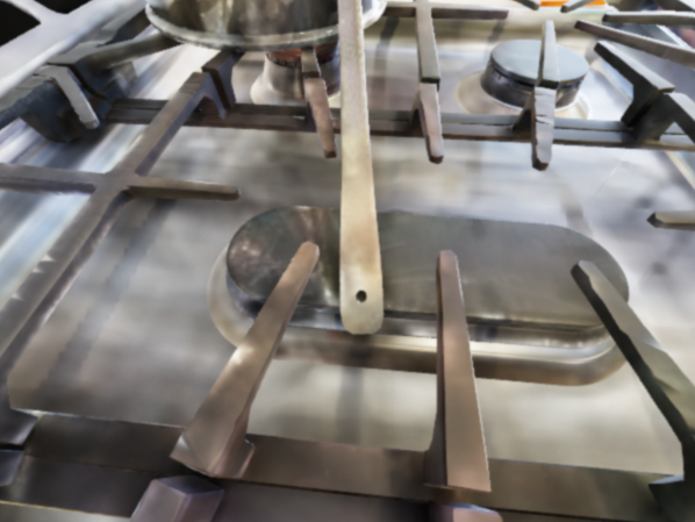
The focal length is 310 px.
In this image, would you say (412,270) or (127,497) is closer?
(127,497)

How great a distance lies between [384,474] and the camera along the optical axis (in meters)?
0.103

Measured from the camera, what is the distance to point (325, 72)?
0.300 meters

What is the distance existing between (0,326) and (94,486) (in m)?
0.061

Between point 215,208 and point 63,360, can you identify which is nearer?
point 63,360

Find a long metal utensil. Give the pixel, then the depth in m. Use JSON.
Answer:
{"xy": [353, 134], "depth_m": 0.148}

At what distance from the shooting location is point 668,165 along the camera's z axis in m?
0.261

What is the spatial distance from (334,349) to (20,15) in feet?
1.036

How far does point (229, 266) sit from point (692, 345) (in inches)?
10.46

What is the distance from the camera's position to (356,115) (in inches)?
5.80

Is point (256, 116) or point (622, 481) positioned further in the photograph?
point (256, 116)

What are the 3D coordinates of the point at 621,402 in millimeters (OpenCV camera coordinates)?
(141, 73, 155)

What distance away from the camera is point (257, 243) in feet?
0.594

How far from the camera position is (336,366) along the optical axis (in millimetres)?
168

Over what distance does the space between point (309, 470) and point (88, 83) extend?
287 millimetres

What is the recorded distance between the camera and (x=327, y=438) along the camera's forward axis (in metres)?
0.149

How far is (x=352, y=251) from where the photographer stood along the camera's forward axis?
0.503 ft

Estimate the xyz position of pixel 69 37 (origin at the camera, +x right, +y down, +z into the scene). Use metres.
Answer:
(-0.204, -0.164, 0.234)
